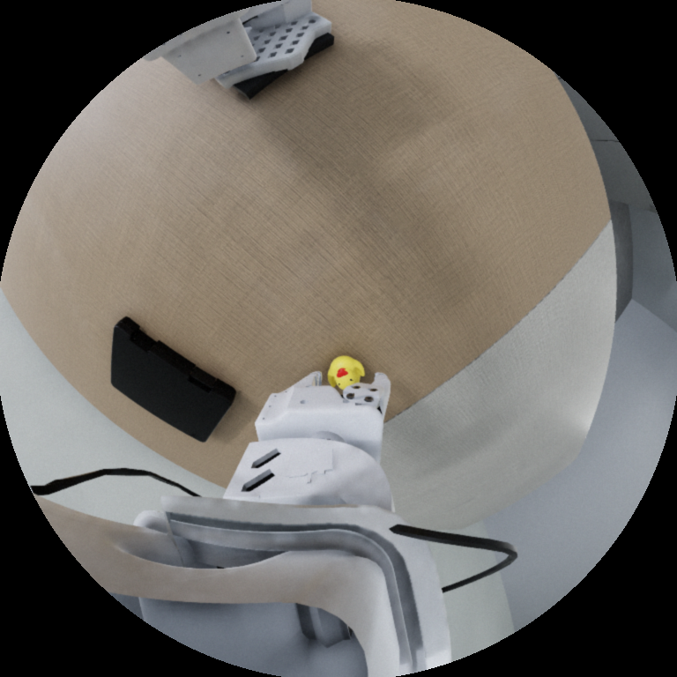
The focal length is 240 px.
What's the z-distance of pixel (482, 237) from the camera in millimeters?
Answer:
Approximately 161 millimetres.
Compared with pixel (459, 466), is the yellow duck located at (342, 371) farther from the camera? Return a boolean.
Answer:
False
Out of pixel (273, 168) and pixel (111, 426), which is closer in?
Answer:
Pixel (273, 168).
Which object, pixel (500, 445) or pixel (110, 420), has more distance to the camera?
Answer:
Pixel (500, 445).
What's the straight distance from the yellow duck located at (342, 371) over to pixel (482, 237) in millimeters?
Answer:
Approximately 166 millimetres.
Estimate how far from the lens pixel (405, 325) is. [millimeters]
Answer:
Approximately 201 millimetres.
